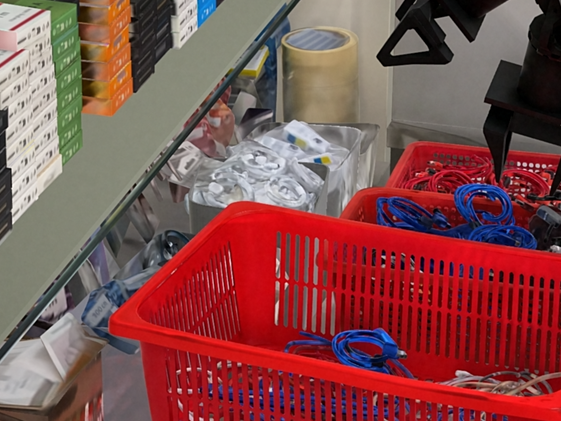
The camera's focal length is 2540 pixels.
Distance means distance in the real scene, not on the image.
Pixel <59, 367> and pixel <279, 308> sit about 0.2 metres from each other.
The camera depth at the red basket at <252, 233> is 2.4 metres.
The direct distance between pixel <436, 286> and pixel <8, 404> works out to 0.4 metres.
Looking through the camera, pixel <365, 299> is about 2.4 metres away.
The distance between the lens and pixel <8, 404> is 2.3 metres.
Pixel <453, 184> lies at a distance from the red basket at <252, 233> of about 0.3 metres.
